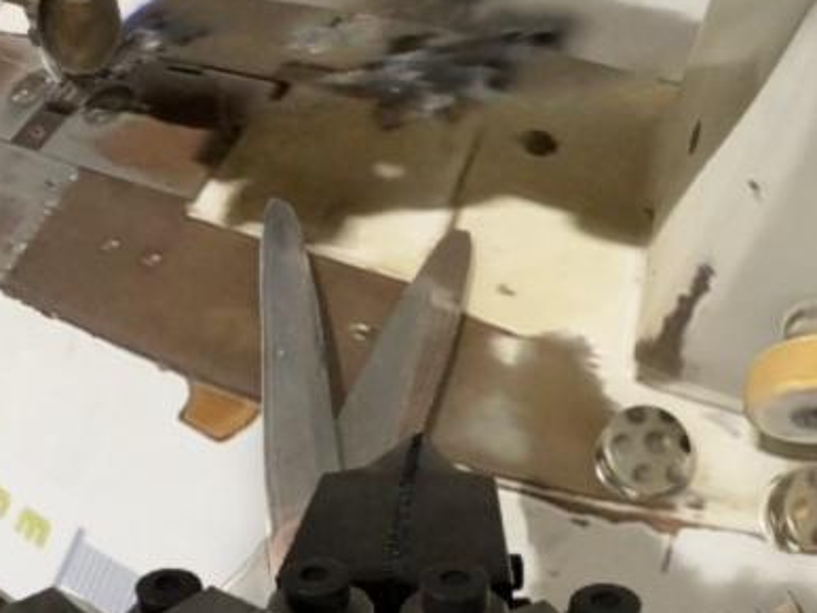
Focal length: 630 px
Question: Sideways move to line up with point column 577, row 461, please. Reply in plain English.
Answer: Maybe 4.0 cm to the right.

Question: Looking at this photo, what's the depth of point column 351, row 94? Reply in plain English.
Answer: 23.9 cm.

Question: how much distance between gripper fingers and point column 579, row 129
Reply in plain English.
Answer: Approximately 14.5 cm.

